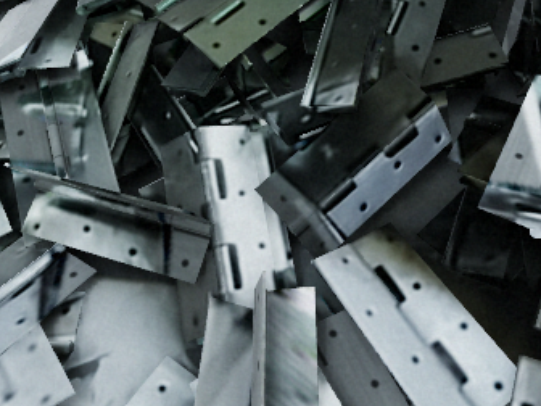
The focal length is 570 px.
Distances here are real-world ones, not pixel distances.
need distance point <372, 36> to point <39, 281>
Reply in plain English. About 0.271m, straight-line.
please estimate depth for point <372, 36>
Reply in plain English. Estimated at 0.388m.
Camera-to-point <535, 169> range? Reply in plain English. Maybe 0.312m.
